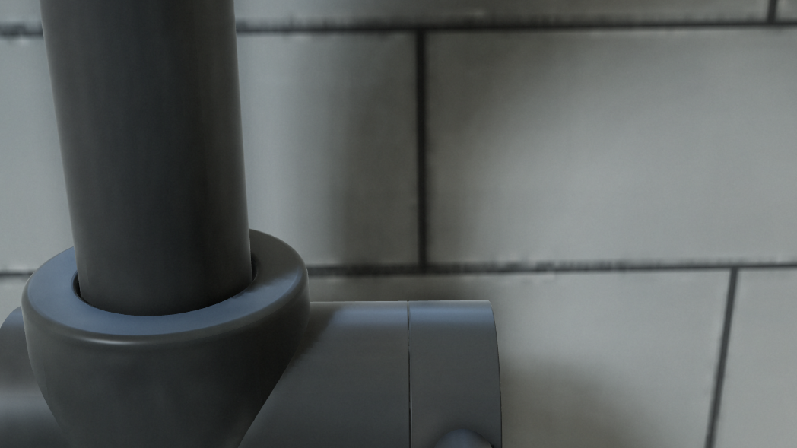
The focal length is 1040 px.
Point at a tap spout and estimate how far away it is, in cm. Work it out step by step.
Pixel: (149, 93)
Edge pixels: (43, 34), (237, 44)
Size in pixels = √((237 - 43)² + (44 - 34)²) = 194 px
True size ≈ 2.0 cm
Distance from the camera = focal length × true size / size in pixels = 1040 × 2.0 / 194 = 10.7 cm
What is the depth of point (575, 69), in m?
0.15
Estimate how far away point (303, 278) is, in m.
0.13
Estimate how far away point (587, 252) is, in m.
0.16
